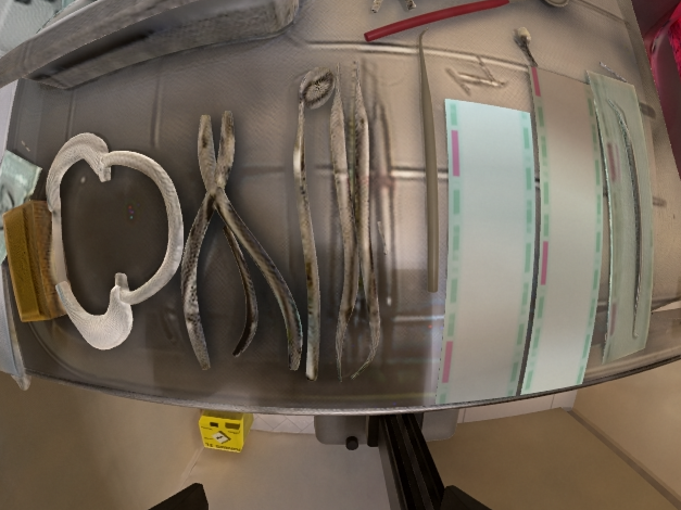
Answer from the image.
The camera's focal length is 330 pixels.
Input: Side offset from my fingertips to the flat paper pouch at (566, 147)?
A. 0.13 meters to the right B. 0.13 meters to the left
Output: A. 0.13 meters to the right
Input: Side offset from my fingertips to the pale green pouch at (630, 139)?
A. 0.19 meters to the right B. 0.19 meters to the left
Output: A. 0.19 meters to the right
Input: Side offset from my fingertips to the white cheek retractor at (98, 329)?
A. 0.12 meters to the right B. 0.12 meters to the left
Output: B. 0.12 meters to the left
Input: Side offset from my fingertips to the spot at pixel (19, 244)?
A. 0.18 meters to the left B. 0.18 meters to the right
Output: A. 0.18 meters to the left
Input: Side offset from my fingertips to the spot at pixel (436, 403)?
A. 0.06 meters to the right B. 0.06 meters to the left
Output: A. 0.06 meters to the right
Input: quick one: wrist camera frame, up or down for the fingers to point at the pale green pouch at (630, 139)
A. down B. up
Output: B. up
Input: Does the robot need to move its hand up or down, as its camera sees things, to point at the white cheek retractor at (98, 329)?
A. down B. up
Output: B. up
